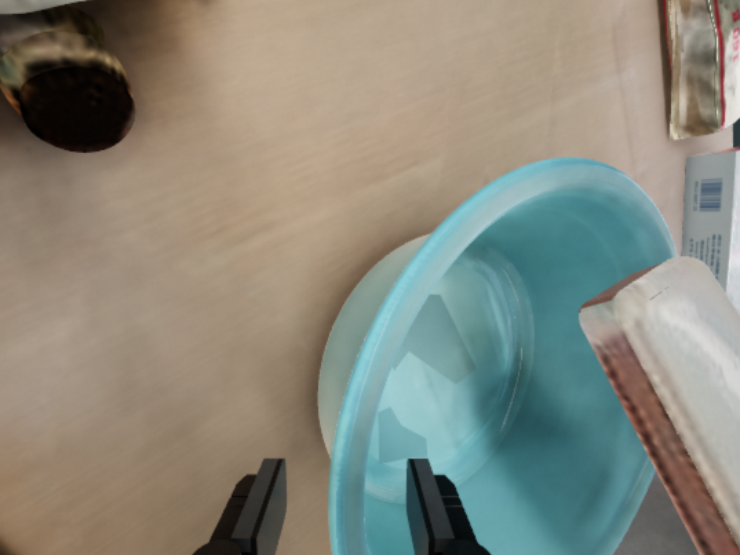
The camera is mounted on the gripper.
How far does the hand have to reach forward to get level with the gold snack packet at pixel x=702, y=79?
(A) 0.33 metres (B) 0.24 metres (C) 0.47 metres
(B) 0.24 metres
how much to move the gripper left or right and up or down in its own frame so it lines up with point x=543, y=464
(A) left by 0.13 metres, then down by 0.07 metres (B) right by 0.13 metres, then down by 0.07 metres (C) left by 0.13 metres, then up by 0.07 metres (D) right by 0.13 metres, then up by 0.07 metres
(B) right by 0.13 metres, then down by 0.07 metres
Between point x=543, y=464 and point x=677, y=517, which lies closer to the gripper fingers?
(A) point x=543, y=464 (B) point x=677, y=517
(A) point x=543, y=464
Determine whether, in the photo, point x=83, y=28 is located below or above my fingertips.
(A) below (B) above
(B) above
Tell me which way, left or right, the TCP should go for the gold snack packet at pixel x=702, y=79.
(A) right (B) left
(A) right
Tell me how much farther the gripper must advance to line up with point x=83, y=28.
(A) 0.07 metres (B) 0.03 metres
(B) 0.03 metres
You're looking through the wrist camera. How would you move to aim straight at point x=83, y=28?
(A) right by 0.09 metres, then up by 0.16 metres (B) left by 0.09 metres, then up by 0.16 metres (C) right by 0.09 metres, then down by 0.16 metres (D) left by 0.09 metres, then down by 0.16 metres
(B) left by 0.09 metres, then up by 0.16 metres
